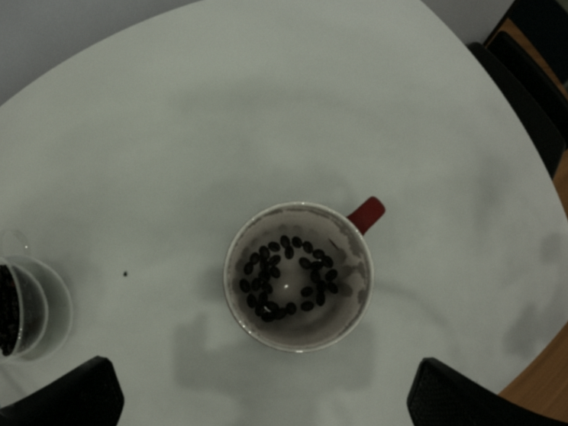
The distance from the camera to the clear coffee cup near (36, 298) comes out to 0.153 m.
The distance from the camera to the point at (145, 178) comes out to 0.247 m.
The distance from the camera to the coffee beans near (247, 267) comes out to 0.215 m.
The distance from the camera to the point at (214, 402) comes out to 0.196 m.
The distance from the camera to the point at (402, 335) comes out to 0.219 m.
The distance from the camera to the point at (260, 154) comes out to 0.258 m.
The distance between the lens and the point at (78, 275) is 0.218 m.
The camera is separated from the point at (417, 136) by 0.275 m.
